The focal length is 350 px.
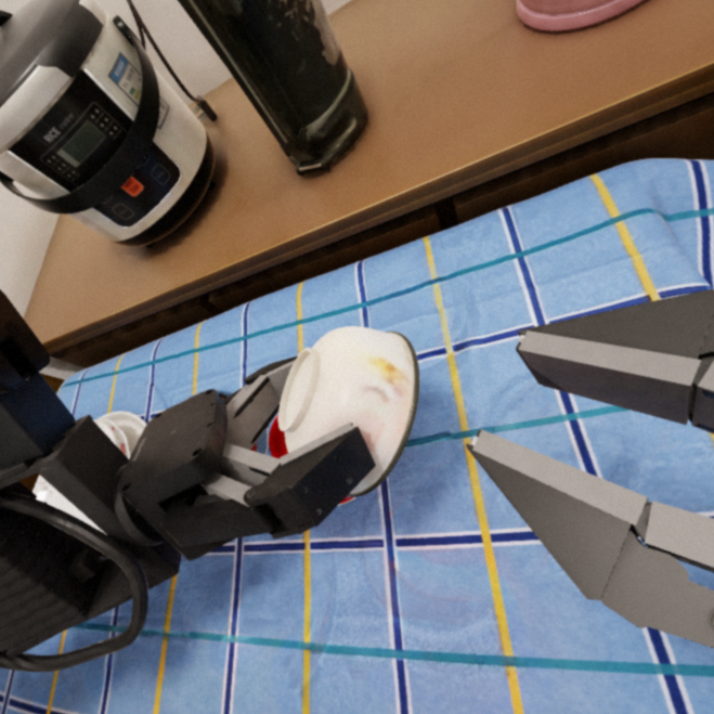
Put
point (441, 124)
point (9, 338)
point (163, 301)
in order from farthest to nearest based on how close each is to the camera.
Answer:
1. point (163, 301)
2. point (441, 124)
3. point (9, 338)

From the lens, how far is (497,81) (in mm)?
368

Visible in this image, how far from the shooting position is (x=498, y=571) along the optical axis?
246 millimetres

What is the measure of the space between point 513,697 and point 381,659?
0.093m

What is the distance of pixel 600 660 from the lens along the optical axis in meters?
0.205

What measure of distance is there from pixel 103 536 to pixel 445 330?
0.293 meters

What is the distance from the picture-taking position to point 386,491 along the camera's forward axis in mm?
307

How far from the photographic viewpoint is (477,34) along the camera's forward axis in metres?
0.410

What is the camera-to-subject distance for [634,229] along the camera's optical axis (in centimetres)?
29.6

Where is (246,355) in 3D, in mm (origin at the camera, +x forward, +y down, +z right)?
(438, 4, -133)

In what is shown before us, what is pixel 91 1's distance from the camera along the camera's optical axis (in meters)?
0.389

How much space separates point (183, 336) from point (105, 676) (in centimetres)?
38.8

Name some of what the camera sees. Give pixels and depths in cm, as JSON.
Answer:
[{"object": "rice cooker", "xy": [100, 101], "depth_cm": 38.5}]

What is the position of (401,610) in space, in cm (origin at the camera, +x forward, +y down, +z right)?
(26.3, 20.2, 3.6)

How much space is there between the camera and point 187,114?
482mm

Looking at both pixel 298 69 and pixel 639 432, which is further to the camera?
pixel 298 69

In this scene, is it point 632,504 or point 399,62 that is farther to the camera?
point 399,62

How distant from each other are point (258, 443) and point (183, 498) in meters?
0.196
